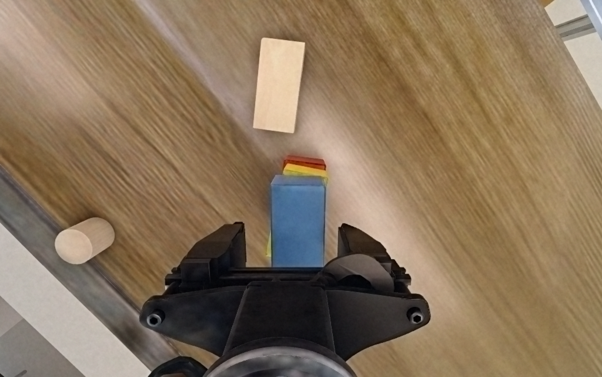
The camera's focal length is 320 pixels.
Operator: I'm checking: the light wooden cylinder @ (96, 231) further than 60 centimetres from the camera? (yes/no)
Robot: No
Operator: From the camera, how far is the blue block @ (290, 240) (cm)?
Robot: Roughly 17.8 centimetres.
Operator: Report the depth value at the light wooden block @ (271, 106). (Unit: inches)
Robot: It's roughly 8.7 inches from the lens.
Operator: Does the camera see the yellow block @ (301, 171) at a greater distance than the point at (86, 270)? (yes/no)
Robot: No
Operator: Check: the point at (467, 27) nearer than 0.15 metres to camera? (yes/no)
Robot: No
